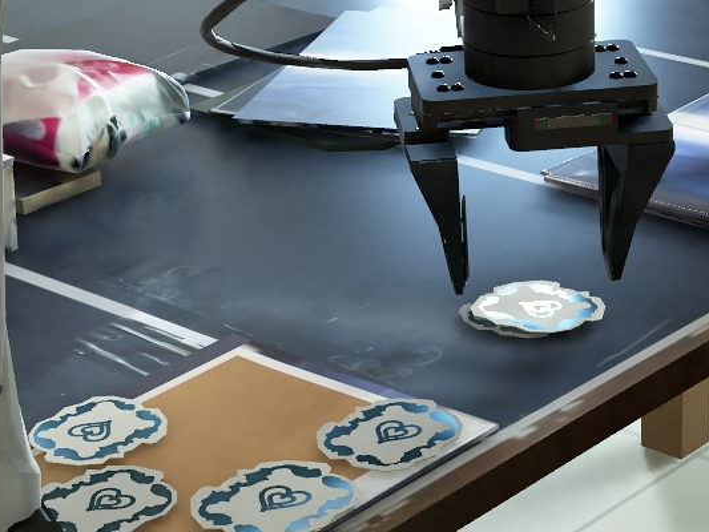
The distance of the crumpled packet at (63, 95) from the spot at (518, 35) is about 31.8 cm.
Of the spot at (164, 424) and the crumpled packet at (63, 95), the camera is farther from the crumpled packet at (63, 95).
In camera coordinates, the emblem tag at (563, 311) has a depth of 105.5 cm.
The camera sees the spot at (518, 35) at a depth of 98.5 cm.
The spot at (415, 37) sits 141.6 cm from the camera.
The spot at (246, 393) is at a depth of 99.8 cm.
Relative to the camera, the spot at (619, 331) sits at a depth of 104.5 cm.
